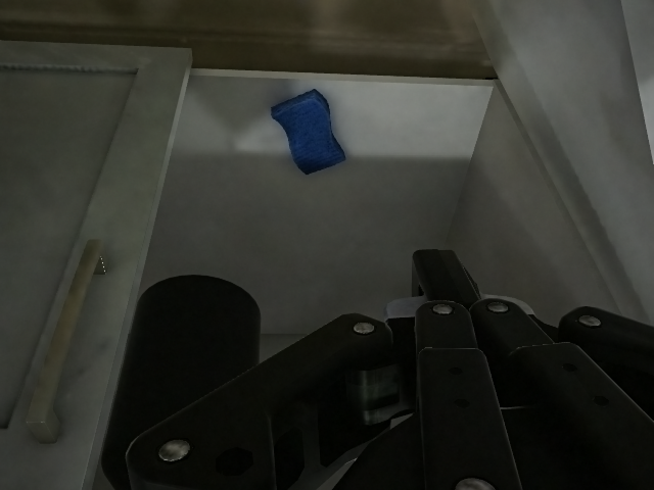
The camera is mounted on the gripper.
The z-distance from the camera to pixel (26,74) is sixty-nine centimetres.
The blue sponge near (309,118) and pixel (26,74) sit about thirty-five centimetres from each other.
Along the camera's viewing axis, the blue sponge near (309,118) is seventy-seven centimetres out.
Of pixel (287,304) and pixel (569,404), nearest the camera position is pixel (569,404).
The camera's distance to pixel (173,460) comes out to eight centimetres.
Ranking pixel (586,257) and pixel (97,327) by depth, the farther comes out as pixel (586,257).
